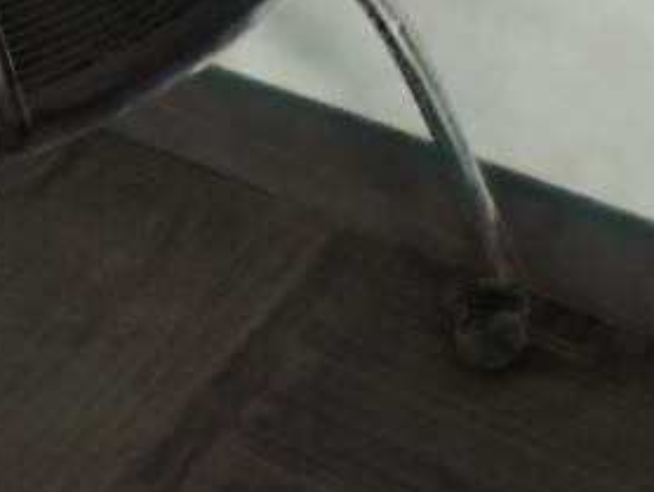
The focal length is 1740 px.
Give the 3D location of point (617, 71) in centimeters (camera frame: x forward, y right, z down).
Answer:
(124.4, 20.8, -12.5)

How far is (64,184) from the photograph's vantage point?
1.513m

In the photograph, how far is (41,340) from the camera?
1.372 metres

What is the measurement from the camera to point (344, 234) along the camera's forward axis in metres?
1.468

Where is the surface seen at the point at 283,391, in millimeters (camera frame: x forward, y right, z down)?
(1334, -33, 112)

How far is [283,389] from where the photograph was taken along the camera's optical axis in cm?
133.6

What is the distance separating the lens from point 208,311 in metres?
1.398

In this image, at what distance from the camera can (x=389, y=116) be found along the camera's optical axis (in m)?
1.385

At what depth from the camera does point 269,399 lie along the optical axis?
4.358 feet

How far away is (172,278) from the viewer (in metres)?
1.426

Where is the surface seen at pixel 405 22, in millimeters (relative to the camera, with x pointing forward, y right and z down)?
(1201, 55, -155)

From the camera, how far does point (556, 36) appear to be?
125.3 cm
